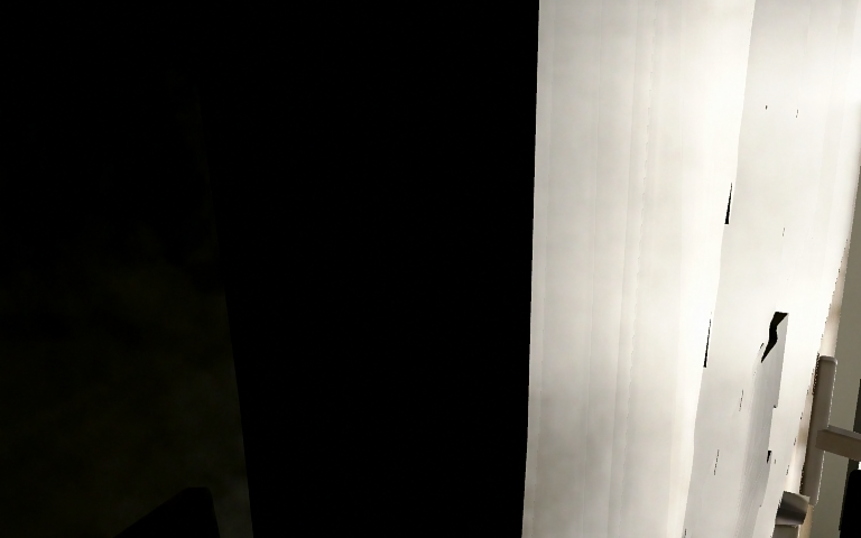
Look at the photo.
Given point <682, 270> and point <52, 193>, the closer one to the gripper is point <682, 270>.
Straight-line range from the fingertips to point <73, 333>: 0.057 m.
